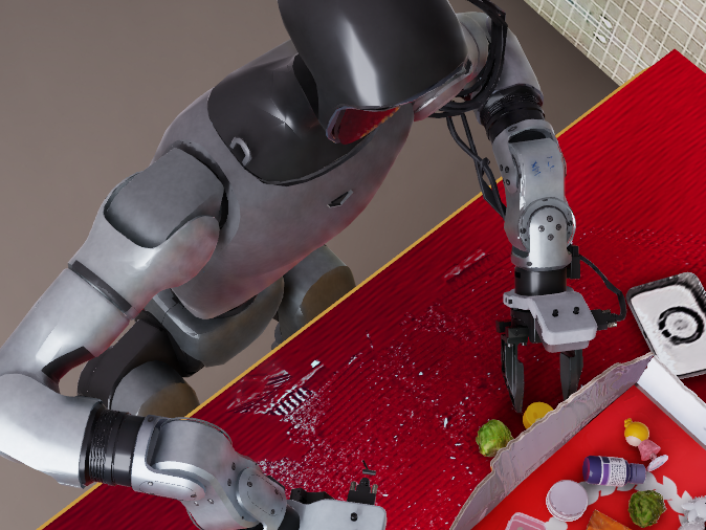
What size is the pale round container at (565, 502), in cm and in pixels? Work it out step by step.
True span ≈ 3.9 cm
Opposite edges: (556, 517), (578, 483)
Span in the image = √((578 − 556)² + (517 − 483)²) = 40 px
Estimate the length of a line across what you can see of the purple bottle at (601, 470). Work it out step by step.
True span ≈ 4.5 cm
Opposite edges: (582, 469), (630, 473)
Span in the image = √((630 − 582)² + (473 − 469)²) = 48 px
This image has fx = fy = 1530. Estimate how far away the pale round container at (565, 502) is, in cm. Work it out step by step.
Distance from the camera = focal length × true span / span in the image = 1530 × 3.9 / 40 = 149.2 cm
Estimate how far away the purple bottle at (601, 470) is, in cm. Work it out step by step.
Distance from the camera = focal length × true span / span in the image = 1530 × 4.5 / 48 = 143.4 cm
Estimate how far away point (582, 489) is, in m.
1.45
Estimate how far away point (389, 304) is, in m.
1.55
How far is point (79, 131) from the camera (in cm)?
253.2
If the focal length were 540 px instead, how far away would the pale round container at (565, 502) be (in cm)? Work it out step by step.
Distance from the camera = focal length × true span / span in the image = 540 × 3.9 / 40 = 52.6 cm
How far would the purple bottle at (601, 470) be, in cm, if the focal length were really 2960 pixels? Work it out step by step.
Distance from the camera = focal length × true span / span in the image = 2960 × 4.5 / 48 = 277.5 cm
